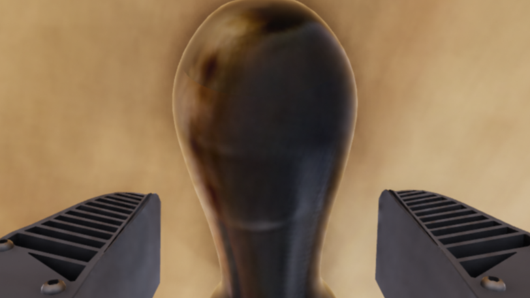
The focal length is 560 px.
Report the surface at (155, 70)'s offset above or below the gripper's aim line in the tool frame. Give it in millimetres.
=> Up: 40 millimetres.
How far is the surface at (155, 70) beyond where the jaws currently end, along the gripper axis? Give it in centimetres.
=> 1.9 centimetres.
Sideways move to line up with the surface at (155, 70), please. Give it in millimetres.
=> Left: 34 millimetres.
